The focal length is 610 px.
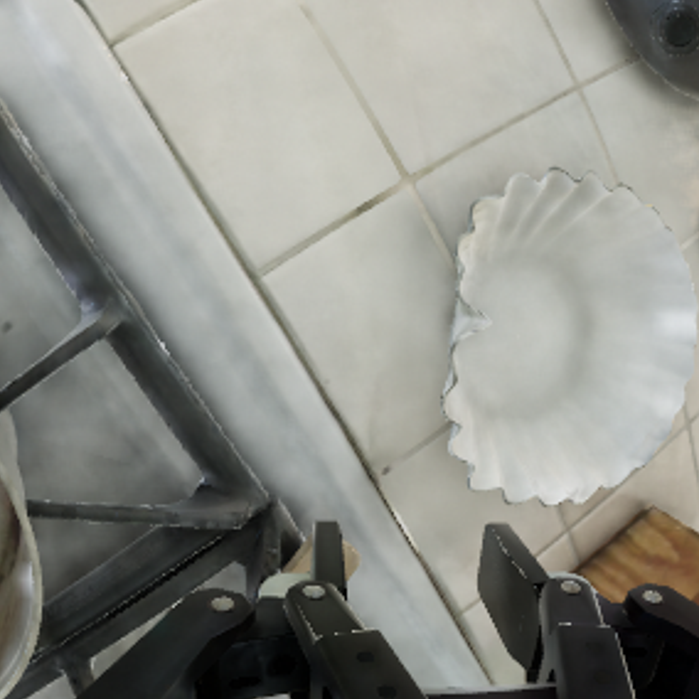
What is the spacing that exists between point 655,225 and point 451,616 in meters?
0.243

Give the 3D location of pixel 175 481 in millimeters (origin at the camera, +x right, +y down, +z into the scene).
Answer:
(-86, 65, 292)

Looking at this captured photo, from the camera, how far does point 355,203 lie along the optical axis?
0.258m

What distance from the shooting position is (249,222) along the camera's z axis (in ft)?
0.802

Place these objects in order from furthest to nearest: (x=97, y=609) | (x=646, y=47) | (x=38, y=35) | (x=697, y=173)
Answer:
(x=697, y=173) > (x=646, y=47) > (x=97, y=609) > (x=38, y=35)

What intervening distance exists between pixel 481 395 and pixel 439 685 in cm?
20.4

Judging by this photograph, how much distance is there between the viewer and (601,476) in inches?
11.00

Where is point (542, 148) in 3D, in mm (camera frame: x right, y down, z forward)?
(95, -100, 284)

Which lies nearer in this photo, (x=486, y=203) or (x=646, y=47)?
(x=486, y=203)

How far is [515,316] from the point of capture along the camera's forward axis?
29.6cm

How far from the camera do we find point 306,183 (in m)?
0.249

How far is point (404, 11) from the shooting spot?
9.74 inches

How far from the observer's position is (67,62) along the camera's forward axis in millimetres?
205

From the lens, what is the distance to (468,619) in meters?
0.331

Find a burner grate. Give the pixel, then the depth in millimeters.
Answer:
(163,550), 259 millimeters

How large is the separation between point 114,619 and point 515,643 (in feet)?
0.676

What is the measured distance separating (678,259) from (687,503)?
210 mm

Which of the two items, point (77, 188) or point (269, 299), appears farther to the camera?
point (269, 299)
